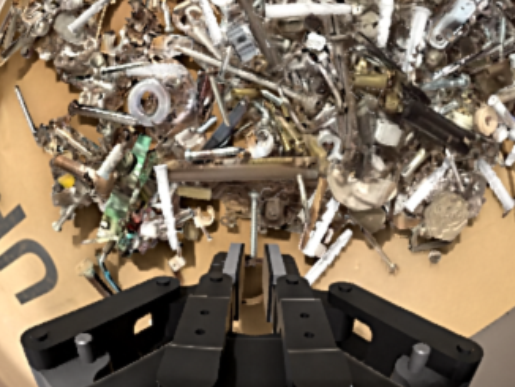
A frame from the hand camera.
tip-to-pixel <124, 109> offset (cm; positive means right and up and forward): [-6.6, 7.6, 1.7]
